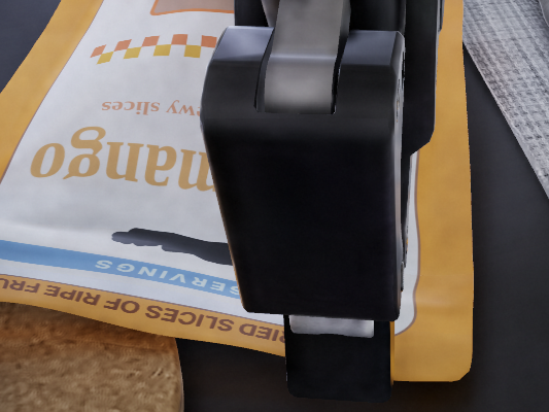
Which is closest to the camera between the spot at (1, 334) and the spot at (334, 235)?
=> spot at (334, 235)
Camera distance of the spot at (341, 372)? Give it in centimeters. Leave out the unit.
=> 25.1
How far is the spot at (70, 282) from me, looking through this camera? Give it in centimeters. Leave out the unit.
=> 29.7
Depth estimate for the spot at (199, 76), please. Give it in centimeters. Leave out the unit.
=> 34.4
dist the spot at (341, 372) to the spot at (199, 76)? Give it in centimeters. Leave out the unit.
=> 12.2
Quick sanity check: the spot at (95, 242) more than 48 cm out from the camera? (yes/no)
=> No
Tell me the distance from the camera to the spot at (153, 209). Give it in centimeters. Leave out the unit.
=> 32.7
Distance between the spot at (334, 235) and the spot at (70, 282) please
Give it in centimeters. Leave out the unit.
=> 12.7
